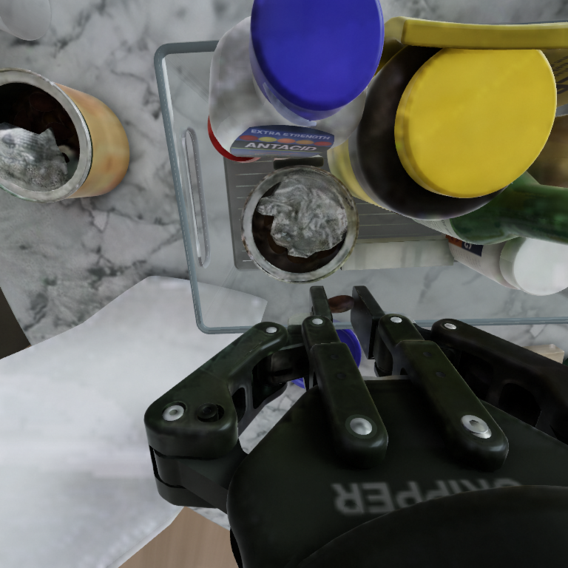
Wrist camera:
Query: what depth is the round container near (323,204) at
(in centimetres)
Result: Approximately 23.4 cm
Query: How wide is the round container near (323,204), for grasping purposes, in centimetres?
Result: Approximately 8.6 cm
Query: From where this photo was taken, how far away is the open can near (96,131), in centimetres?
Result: Approximately 23.4 cm
